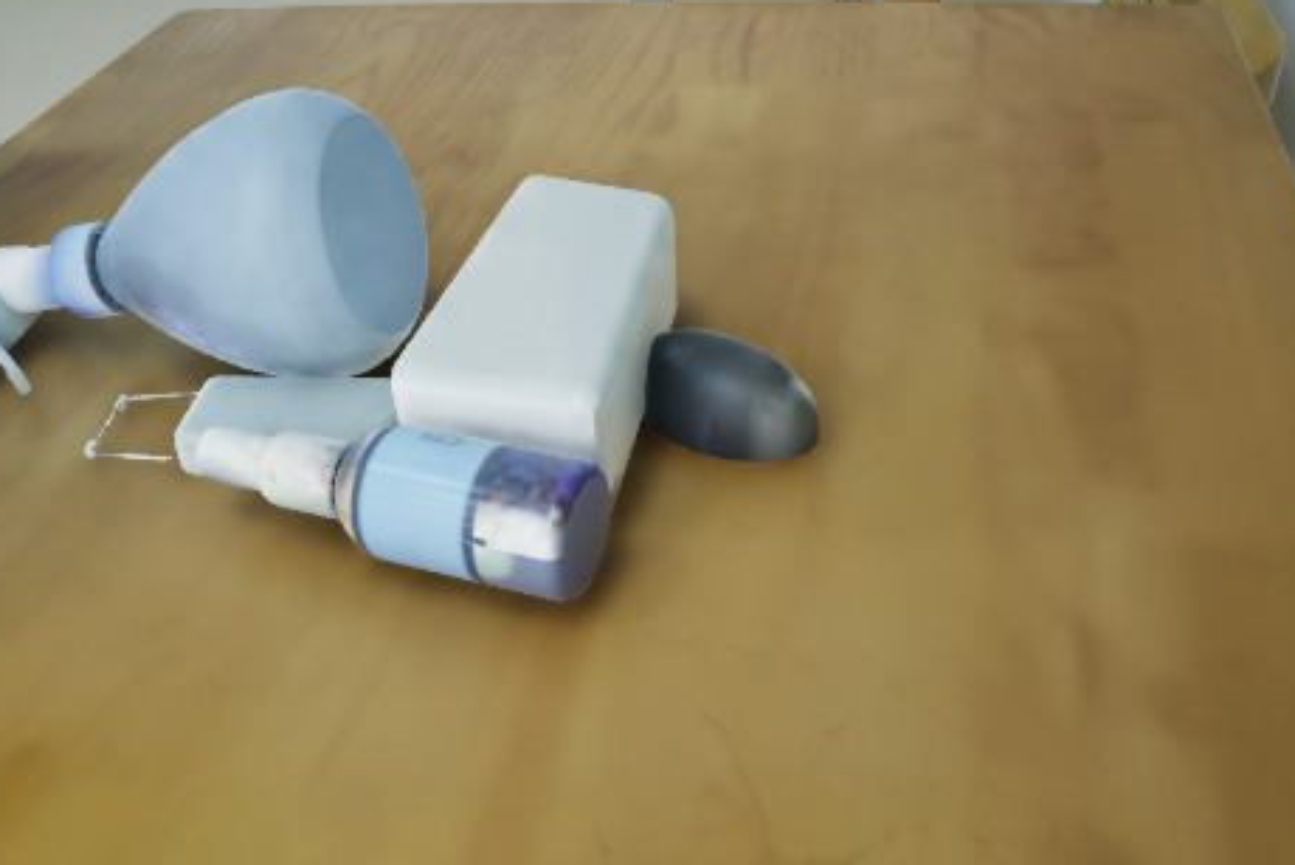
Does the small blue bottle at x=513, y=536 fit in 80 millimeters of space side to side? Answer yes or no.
Yes.
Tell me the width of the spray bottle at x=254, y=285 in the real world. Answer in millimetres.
93
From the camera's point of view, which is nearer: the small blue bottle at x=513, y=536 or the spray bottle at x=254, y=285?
small blue bottle
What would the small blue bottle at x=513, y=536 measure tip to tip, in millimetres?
76
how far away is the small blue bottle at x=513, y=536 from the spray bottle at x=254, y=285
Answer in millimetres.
127
